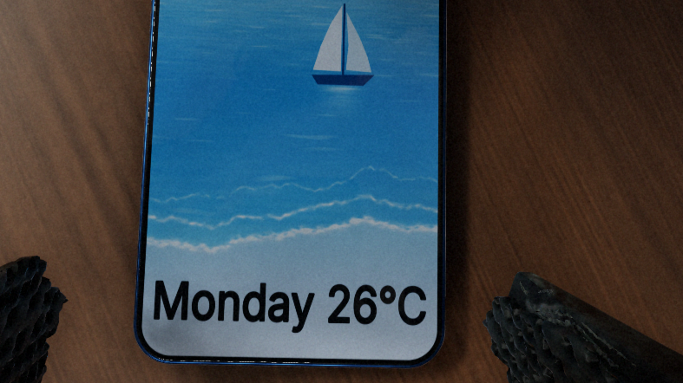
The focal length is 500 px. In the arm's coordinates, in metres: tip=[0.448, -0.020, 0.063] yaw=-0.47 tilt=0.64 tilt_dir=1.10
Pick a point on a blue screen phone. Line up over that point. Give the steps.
Blue screen phone: at (345, 229)
Where the gripper would land: (279, 278)
Gap right in the picture ≈ 0.016 m
Gap up in the picture ≈ 0.013 m
Picture right, in the arm's axes = (cos(yaw), sin(yaw)) = (cos(-0.47), sin(-0.47)) = (0.892, -0.453)
Picture up, in the arm's axes = (-sin(yaw), cos(yaw)) = (0.453, 0.892)
Move = gap right × picture right + gap up × picture up = 0.016 × (0.892, -0.453) + 0.013 × (0.453, 0.892) = (0.020, 0.004) m
New position = tip + move = (0.448, -0.020) + (0.020, 0.004) = (0.468, -0.016) m
Distance to move = √(0.020² + 0.004²) = 0.02040 m
Lined up already (within 0.02 m)? 0.02040 ≥ 0.02, so no
